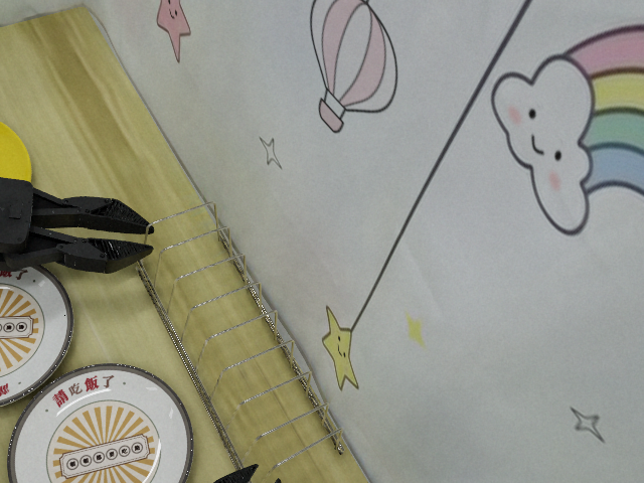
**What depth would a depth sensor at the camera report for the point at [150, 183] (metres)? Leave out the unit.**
0.911

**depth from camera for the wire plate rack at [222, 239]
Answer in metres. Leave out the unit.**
0.885

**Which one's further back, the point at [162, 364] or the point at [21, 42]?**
point at [21, 42]

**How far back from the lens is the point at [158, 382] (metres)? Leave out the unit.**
0.770

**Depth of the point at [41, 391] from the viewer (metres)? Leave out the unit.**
0.742

